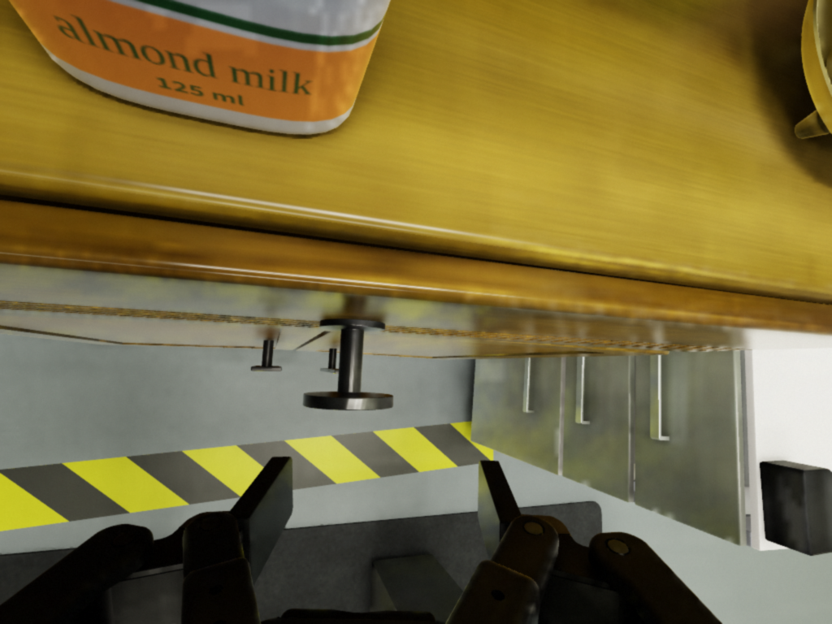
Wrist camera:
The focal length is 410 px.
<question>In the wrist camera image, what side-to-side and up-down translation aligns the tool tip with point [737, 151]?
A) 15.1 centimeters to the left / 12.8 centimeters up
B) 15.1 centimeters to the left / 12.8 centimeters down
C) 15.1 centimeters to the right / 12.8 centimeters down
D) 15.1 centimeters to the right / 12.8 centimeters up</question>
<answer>D</answer>
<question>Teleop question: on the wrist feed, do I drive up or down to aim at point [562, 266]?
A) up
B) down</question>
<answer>A</answer>
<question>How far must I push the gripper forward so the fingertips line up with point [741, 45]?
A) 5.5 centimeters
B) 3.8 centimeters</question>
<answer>A</answer>
